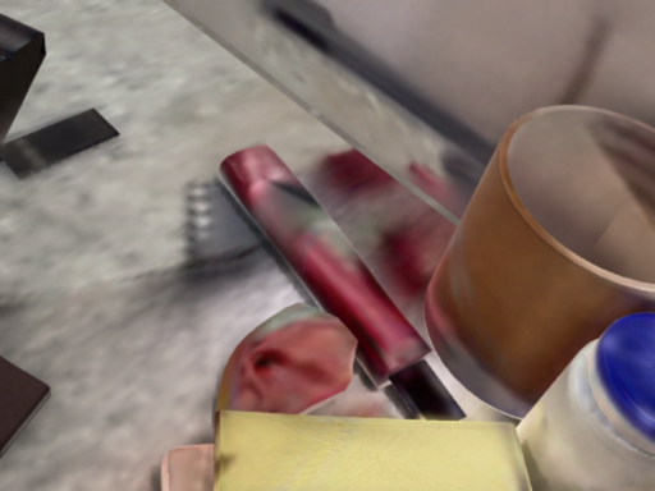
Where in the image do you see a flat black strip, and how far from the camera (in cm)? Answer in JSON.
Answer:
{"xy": [21, 150], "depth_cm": 31.2}

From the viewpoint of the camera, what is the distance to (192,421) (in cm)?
25.4

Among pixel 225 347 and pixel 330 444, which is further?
pixel 225 347

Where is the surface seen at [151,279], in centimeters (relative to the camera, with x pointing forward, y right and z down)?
(28.7, -6.5, 1.3)

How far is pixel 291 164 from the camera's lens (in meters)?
0.341

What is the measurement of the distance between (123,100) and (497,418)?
0.686 ft

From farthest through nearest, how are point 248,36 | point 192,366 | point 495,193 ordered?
1. point 248,36
2. point 192,366
3. point 495,193

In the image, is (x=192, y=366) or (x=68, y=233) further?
(x=68, y=233)

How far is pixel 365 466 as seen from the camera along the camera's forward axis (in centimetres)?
21.7

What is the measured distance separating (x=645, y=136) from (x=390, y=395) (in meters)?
0.128

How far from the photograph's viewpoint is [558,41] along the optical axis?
29.6 cm

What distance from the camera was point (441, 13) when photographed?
0.325 metres

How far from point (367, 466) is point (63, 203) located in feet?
0.531

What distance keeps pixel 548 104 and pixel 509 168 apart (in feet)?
0.156

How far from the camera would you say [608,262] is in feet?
1.018

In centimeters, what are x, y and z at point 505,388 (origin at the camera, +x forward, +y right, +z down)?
(27.0, 6.2, 5.0)

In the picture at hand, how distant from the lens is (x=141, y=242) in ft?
0.974

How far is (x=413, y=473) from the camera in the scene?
0.216 metres
